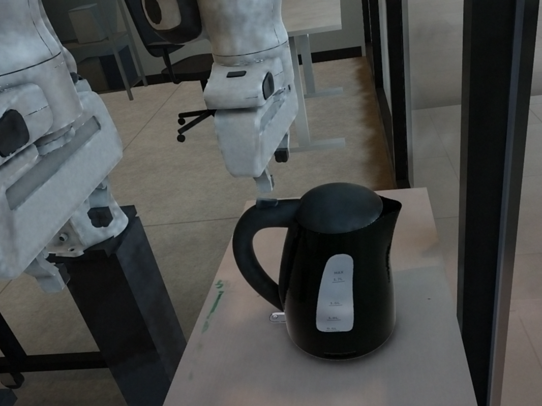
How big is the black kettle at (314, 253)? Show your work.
Real size ≈ 23.5 cm
Edge pixels: (309, 354), (319, 185)
Apparent size = √((319 - 309)² + (354 - 185)²) = 169 px
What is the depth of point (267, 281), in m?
0.697
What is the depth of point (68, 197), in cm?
38.8
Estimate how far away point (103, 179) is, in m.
0.458
